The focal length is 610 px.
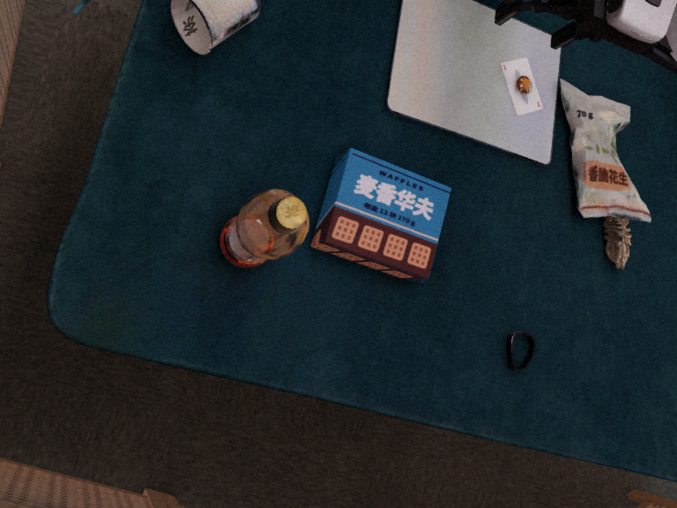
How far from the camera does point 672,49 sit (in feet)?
3.703

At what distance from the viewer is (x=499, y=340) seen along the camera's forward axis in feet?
3.018

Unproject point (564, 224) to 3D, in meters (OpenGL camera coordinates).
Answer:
(0.367, 0.048, -0.996)

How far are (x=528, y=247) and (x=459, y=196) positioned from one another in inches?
5.66

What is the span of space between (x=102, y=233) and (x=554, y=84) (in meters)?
0.743

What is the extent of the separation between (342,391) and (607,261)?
1.702ft

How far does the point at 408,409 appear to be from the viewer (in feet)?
2.782

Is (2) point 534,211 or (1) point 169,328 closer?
(1) point 169,328

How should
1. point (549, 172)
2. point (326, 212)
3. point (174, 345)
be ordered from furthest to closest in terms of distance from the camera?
point (549, 172) > point (326, 212) > point (174, 345)

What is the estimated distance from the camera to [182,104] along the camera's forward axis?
77.5 centimetres

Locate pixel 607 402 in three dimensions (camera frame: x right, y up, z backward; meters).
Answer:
(0.433, -0.239, -0.988)

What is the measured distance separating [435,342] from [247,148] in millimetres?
376

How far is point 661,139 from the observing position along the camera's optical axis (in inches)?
43.60

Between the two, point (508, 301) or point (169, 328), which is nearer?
point (169, 328)

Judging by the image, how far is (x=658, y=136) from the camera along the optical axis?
110.5 cm

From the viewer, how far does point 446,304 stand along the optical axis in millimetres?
891

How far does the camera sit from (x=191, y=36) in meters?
0.788
